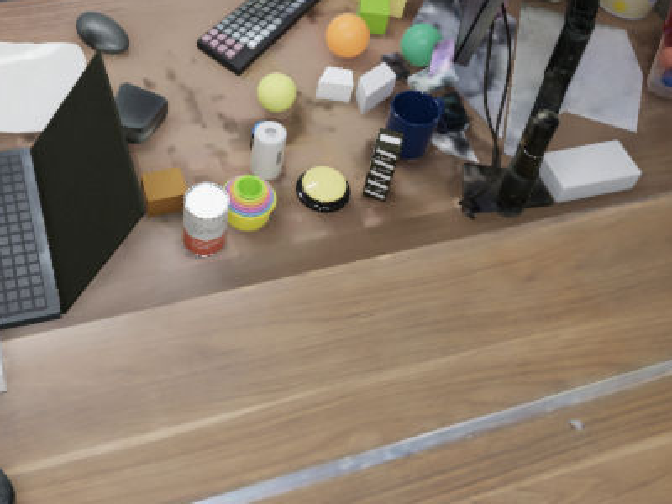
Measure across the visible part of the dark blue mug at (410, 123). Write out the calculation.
Actual size ~ 7.7 cm
Opposite edges: (388, 114), (433, 133)
Apparent size = sqrt((433 - 388)**2 + (133 - 114)**2) = 49 px
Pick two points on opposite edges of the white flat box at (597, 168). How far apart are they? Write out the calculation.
Actual size ~ 15.0 cm
Opposite edges: (541, 179), (633, 162)
Apparent size = sqrt((633 - 541)**2 + (179 - 162)**2) = 94 px
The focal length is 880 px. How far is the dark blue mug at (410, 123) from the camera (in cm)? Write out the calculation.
Distance from the camera = focal length * actual size / apparent size = 880 * 7.7 / 49 = 138.3 cm
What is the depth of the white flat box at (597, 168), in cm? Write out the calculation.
Distance from the camera = focal length * actual size / apparent size = 880 * 15.0 / 94 = 140.4 cm
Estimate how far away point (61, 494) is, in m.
1.009
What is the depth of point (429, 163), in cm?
144.5
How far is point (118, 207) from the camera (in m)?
1.169
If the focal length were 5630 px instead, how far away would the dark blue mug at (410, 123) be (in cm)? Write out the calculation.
Distance from the camera = focal length * actual size / apparent size = 5630 * 7.7 / 49 = 884.7 cm
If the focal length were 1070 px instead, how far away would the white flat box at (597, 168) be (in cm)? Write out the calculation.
Distance from the camera = focal length * actual size / apparent size = 1070 * 15.0 / 94 = 170.7 cm
